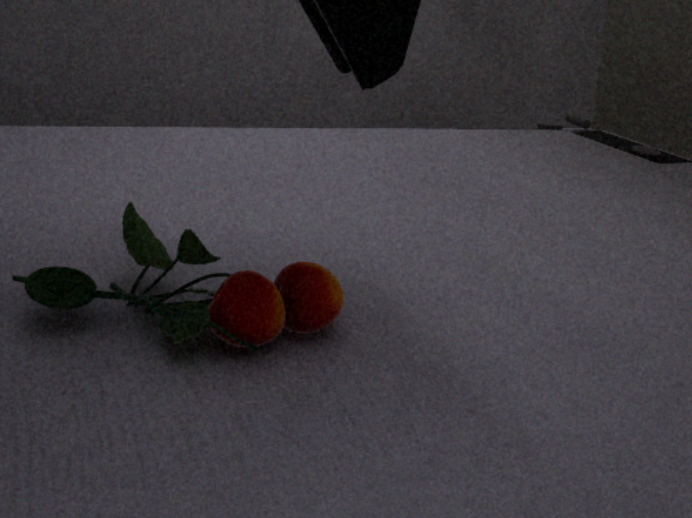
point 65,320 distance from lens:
10.6 in
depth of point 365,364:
10.1 in
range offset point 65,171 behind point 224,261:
4.4 in
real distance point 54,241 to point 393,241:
5.8 in
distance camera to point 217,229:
14.6 in
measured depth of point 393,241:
14.7 in
